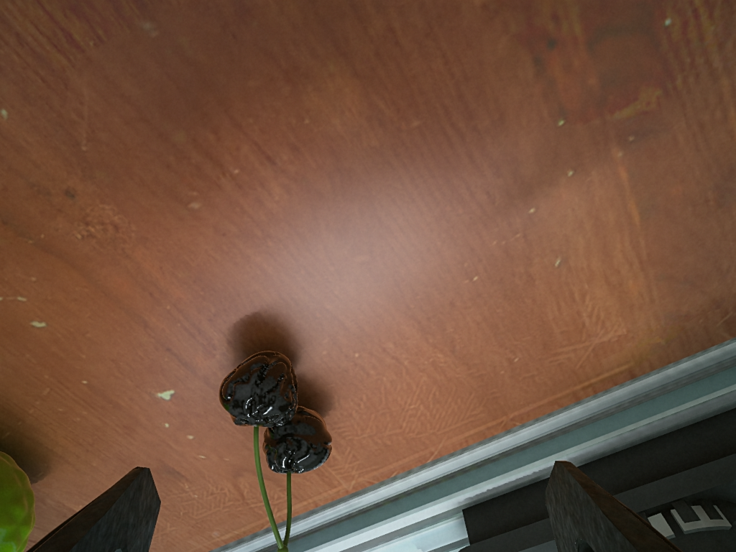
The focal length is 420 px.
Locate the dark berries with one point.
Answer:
[274,392]

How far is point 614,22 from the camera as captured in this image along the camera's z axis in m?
0.122

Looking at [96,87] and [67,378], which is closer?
[96,87]

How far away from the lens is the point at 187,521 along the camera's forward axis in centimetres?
23.3

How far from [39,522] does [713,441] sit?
34.5cm

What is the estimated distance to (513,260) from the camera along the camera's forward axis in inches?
6.25

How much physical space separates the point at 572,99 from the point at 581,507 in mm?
113

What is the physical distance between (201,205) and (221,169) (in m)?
0.015

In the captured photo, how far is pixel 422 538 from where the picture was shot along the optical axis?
24.7 centimetres

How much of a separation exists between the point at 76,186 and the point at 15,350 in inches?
3.26

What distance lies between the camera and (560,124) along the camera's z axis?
135 millimetres

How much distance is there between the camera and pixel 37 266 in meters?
0.155

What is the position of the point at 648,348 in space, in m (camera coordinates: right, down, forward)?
(0.120, 0.031, 0.181)

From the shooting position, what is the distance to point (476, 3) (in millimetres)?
119

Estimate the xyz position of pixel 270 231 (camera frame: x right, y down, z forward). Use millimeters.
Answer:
(-35, -16, 150)

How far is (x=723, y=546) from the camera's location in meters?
0.171

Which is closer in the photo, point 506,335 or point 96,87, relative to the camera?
point 96,87
